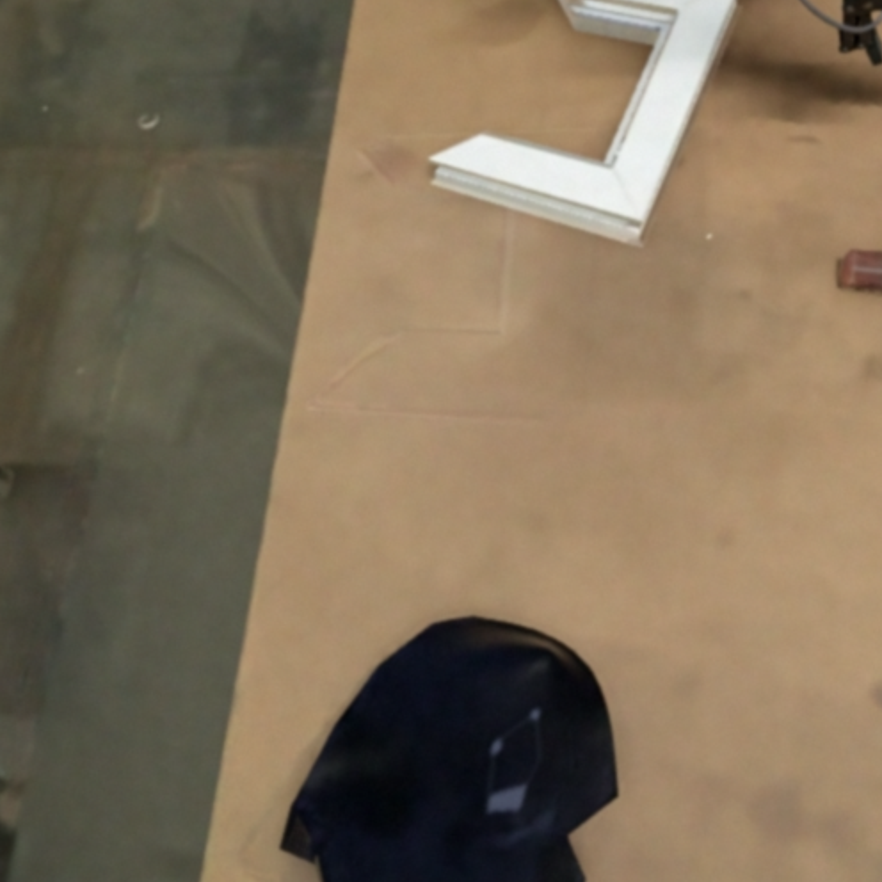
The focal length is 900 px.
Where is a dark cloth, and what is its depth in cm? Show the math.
Pixel: (441, 731)
Edge pixels: (325, 743), (574, 851)
Size in pixels = sqrt((574 - 325)**2 + (851 - 743)**2) = 271 px
Actual size ~ 18.4 cm
Depth = focal length * actual size / size in pixels = 900 * 18.4 / 271 = 61.1 cm
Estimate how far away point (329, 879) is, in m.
0.63
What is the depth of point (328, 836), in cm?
63.9
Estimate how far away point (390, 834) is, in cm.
62.5
